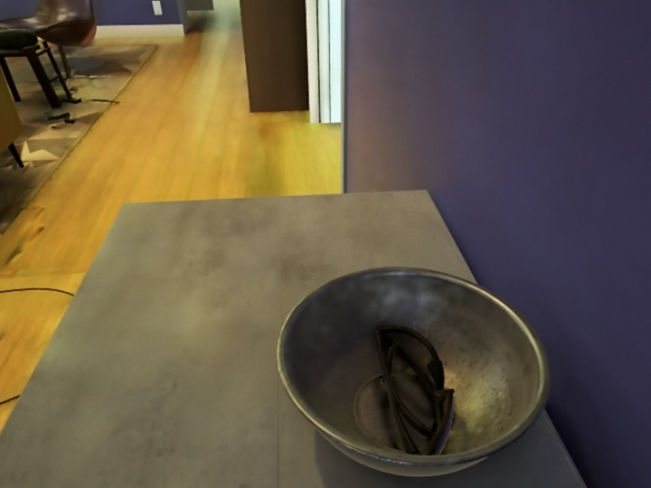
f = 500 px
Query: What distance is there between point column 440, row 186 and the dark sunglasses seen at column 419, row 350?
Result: My estimate is 0.315 m.
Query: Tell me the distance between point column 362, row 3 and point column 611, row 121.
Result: approx 0.966 m
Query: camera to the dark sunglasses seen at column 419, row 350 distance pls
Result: Roughly 0.434 m.
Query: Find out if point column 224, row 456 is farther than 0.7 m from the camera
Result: No
